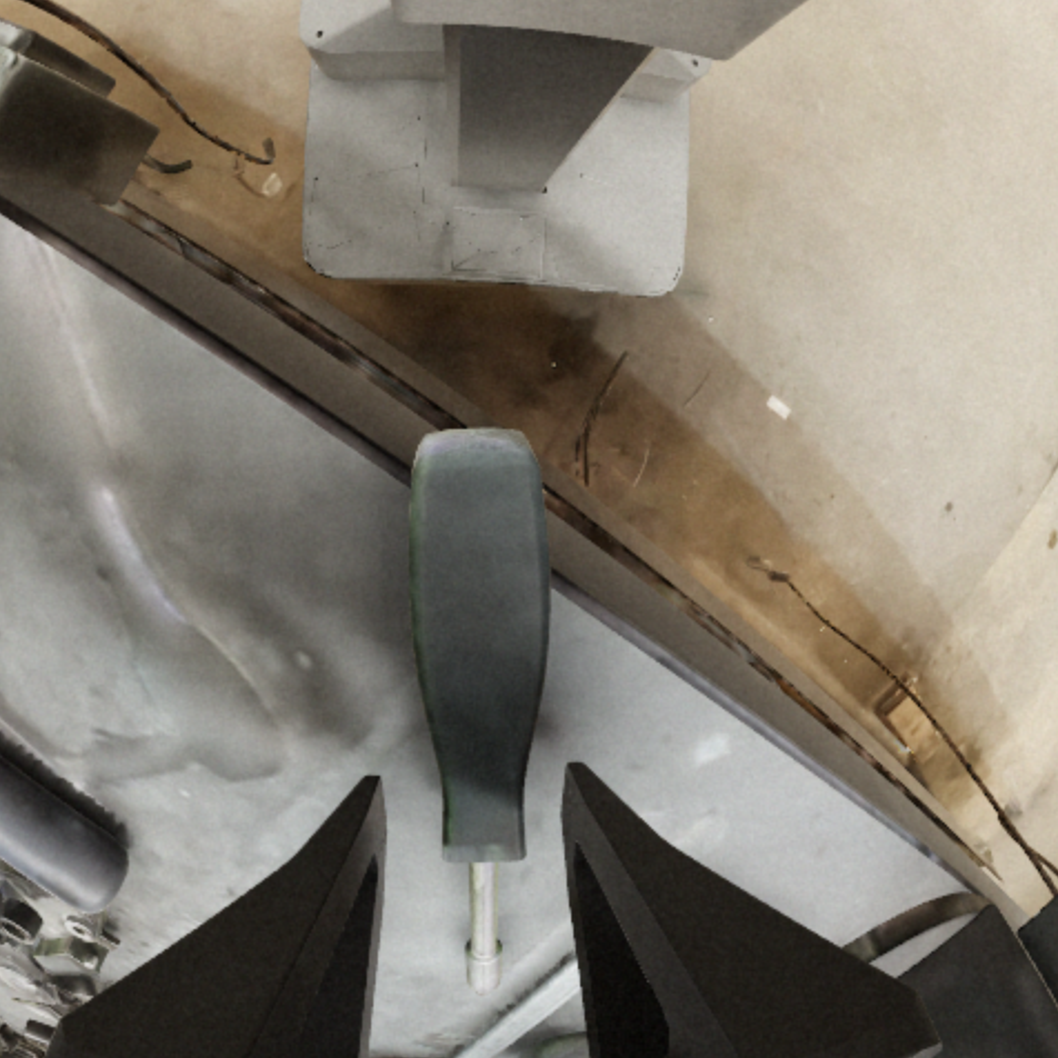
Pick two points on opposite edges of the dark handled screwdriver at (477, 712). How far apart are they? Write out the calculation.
Real span: about 1.8 cm
Endpoints: (424, 712), (537, 712)
Span in the image = 537 - 424 = 113 px
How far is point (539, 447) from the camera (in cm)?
107.1
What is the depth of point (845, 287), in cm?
92.6
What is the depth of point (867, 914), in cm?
15.6
